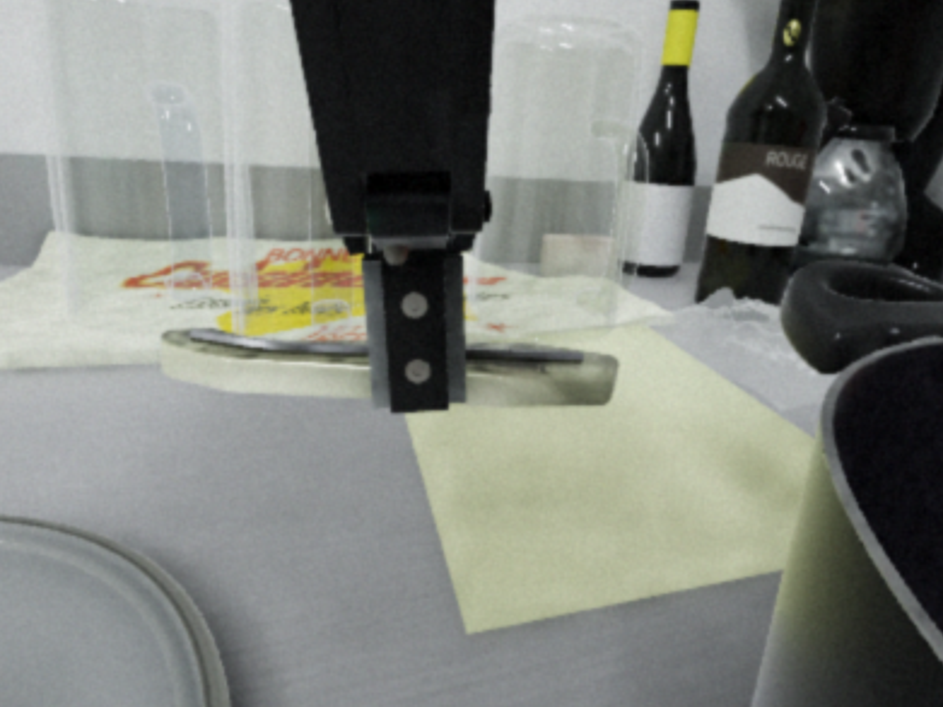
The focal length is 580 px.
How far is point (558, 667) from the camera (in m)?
0.170
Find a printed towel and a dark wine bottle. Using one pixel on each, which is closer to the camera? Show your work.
Printed towel: pixel (34, 331), depth ≈ 36.5 cm
Dark wine bottle: pixel (765, 203), depth ≈ 48.1 cm
Depths: 36.5 < 48.1
Answer: printed towel
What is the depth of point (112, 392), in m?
0.308
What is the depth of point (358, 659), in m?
0.167
